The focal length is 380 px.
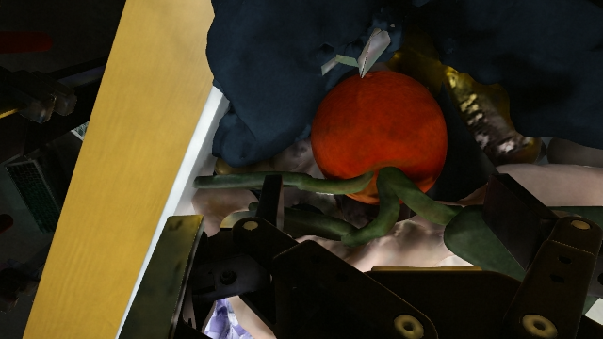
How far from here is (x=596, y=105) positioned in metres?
0.17

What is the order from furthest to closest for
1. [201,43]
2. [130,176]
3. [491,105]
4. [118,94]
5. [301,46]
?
1. [130,176]
2. [118,94]
3. [201,43]
4. [491,105]
5. [301,46]

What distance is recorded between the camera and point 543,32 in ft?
0.52

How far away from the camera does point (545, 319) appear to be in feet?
0.25

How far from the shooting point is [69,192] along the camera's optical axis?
1.308 ft

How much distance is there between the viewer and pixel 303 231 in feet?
0.77

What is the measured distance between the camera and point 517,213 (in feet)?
0.45

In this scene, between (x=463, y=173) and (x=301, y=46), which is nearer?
(x=301, y=46)

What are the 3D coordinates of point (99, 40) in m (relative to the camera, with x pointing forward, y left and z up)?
(1.063, 0.571, 0.363)

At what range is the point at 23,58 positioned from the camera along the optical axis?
109.5 cm

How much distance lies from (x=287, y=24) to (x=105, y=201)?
0.33m

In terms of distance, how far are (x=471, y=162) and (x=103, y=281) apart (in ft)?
1.41

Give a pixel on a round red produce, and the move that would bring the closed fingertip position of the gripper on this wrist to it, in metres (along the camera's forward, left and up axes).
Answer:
(392, 123), offset (0.002, -0.007, 0.027)

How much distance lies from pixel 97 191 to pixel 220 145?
253 millimetres

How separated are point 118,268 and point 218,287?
0.38 m

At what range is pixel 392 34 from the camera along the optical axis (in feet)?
0.60

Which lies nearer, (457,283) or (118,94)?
(457,283)

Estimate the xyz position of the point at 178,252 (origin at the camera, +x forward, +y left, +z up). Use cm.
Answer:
(9.8, 3.2, -2.2)
